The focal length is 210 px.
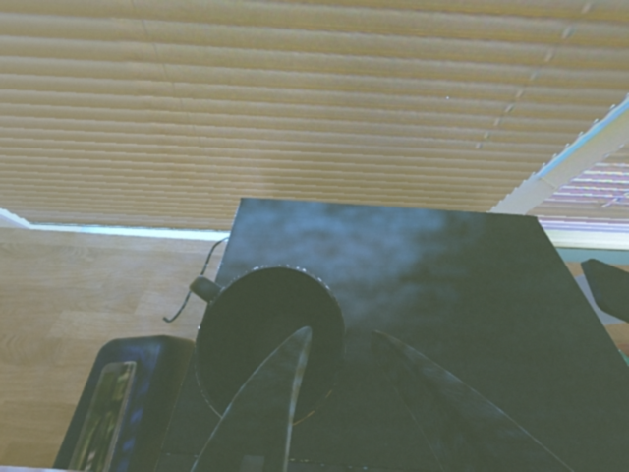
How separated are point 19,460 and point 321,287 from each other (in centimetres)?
60.9

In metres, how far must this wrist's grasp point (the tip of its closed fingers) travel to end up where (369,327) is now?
0.093

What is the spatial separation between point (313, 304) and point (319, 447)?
112 mm

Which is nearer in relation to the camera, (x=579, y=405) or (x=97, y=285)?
(x=579, y=405)

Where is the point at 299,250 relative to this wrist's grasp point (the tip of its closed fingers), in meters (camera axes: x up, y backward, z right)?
(0.049, -0.125, -0.036)

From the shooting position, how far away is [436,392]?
0.075 m

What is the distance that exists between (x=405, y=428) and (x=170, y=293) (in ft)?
1.664

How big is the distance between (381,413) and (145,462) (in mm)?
284

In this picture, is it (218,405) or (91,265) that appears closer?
(218,405)

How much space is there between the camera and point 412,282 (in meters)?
0.244

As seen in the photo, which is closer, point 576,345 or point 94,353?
point 576,345

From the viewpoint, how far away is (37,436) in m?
0.351

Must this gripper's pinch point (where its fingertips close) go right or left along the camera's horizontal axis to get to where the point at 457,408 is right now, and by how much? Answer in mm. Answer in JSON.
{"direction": "right", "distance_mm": 28}

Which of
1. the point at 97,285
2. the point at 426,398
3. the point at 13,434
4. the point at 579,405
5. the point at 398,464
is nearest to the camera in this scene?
the point at 426,398

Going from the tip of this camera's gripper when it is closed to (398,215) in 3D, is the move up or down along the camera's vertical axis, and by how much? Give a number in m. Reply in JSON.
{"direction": "up", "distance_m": 0.095}

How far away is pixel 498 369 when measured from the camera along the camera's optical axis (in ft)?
0.658

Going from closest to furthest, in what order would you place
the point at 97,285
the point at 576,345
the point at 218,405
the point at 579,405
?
the point at 218,405, the point at 579,405, the point at 576,345, the point at 97,285

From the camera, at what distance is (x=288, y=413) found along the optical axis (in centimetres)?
6.3

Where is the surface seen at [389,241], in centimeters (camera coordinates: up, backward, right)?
(-0.7, -27.3, 9.8)

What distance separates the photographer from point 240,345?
176mm

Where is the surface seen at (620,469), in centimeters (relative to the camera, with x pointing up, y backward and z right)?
(-18.6, -16.8, 24.4)

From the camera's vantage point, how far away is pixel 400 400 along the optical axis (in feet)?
0.610

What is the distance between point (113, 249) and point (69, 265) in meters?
0.094

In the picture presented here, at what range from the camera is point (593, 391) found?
19.3 cm

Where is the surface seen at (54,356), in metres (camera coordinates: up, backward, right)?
(-0.235, -0.410, -0.507)

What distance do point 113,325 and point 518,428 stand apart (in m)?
0.627

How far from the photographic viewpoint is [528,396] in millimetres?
190
